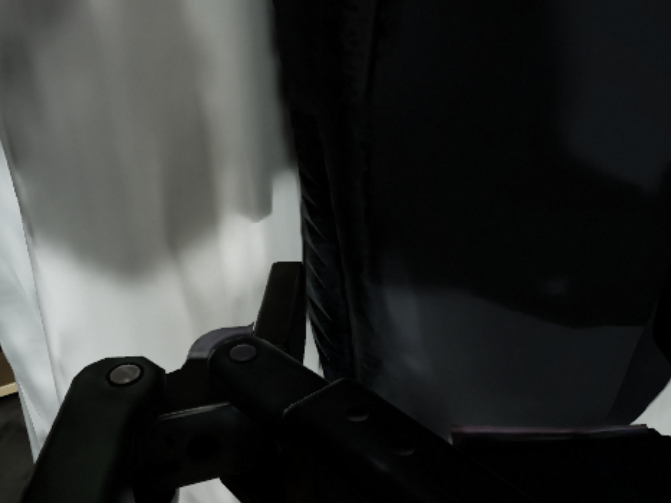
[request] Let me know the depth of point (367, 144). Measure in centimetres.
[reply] Close to 14.8 cm.
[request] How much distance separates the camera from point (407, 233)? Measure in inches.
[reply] Around 6.0 in.
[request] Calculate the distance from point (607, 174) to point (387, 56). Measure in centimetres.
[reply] They're about 5.1 cm apart.
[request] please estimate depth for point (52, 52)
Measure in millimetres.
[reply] Point (52, 52) sits about 186 mm away.
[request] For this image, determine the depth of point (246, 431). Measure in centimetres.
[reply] About 11.4 cm.
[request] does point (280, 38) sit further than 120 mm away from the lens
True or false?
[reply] true
